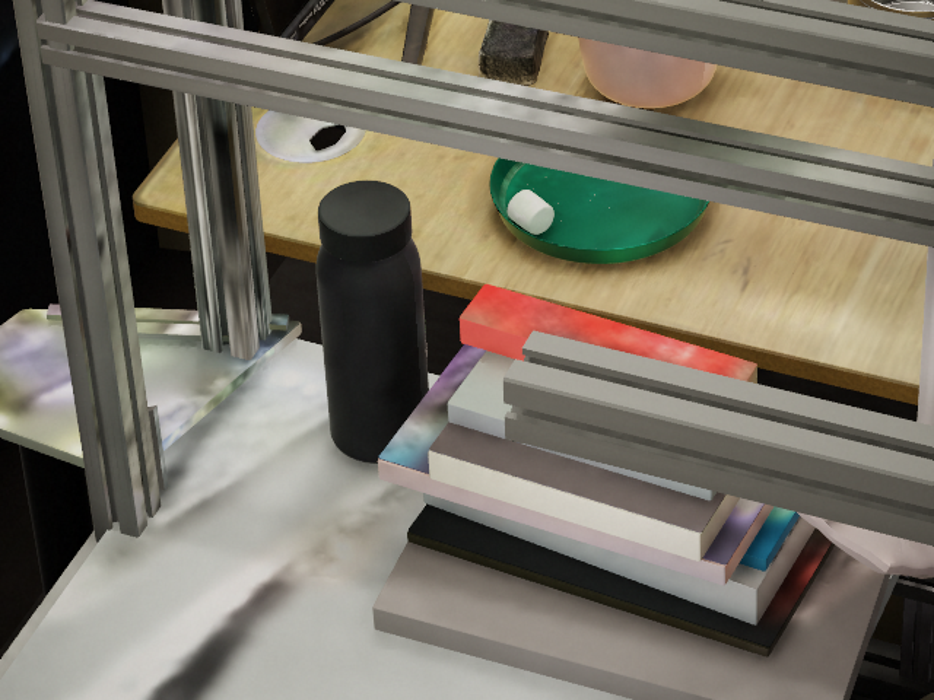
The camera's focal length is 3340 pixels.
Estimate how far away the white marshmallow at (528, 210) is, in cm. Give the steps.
Actual span ~ 3.7 cm
Endpoints: (512, 198), (548, 225)
Span in the image = sqrt((548 - 512)**2 + (225 - 198)**2) = 45 px
Distance from the camera = focal length * actual span / span in the image = 3340 * 3.7 / 45 = 274.6 cm
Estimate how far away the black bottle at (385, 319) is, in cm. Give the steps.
Actual span ~ 7.9 cm
Endpoints: (321, 325), (424, 317)
Span in the image = sqrt((424 - 321)**2 + (325 - 317)**2) = 103 px
Distance from the camera = focal length * actual span / span in the image = 3340 * 7.9 / 103 = 256.2 cm
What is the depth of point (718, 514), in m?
2.381
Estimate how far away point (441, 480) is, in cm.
244.5
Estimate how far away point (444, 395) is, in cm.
252.0
